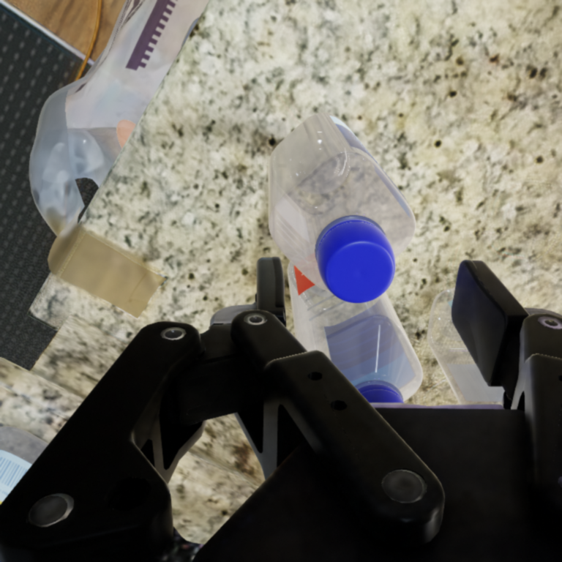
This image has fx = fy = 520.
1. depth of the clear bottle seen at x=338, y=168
9.1 inches
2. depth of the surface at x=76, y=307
16.2 inches
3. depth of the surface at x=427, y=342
17.0 inches
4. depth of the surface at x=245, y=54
13.1 inches
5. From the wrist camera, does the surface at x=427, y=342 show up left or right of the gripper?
right
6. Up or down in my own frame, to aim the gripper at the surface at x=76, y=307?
down
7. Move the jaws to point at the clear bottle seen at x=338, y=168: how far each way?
0.0 inches left and 0.8 inches up
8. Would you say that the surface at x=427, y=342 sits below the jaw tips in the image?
yes
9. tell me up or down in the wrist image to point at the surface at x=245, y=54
up
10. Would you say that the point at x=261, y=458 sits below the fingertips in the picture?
yes
